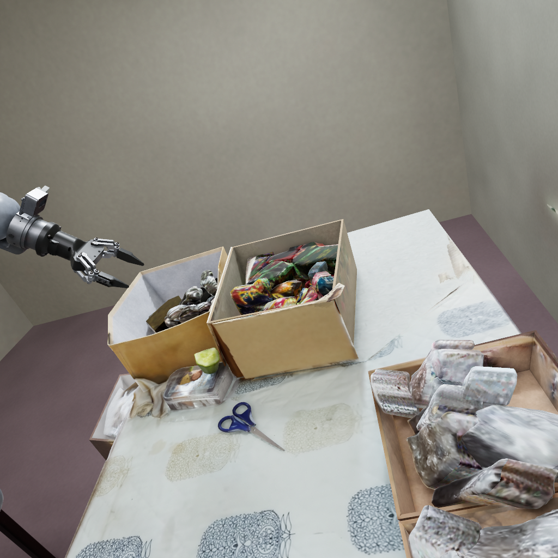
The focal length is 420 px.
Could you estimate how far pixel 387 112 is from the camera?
236.2cm

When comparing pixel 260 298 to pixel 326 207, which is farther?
pixel 326 207

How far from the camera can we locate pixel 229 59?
228.8cm

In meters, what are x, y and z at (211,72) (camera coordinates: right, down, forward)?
(-0.375, -1.152, 2.330)

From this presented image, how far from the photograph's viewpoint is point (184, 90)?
239.3 cm

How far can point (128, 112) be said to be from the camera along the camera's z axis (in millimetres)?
2482

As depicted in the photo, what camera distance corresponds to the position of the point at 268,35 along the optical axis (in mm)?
2215

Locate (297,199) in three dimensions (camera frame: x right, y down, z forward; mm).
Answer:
(120, -510, 2674)

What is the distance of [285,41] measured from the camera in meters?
2.222

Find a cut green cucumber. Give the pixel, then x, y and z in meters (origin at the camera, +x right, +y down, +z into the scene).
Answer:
(208, 358), at (-0.139, 0.158, 0.831)

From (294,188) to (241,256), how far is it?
1.643 m

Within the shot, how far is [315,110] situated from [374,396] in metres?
2.108

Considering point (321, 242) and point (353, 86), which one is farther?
point (353, 86)

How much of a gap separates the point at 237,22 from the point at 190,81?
40.0cm

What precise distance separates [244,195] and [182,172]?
416mm

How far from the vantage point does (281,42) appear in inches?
87.66

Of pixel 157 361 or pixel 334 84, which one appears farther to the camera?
pixel 334 84

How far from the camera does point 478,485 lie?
43.4cm
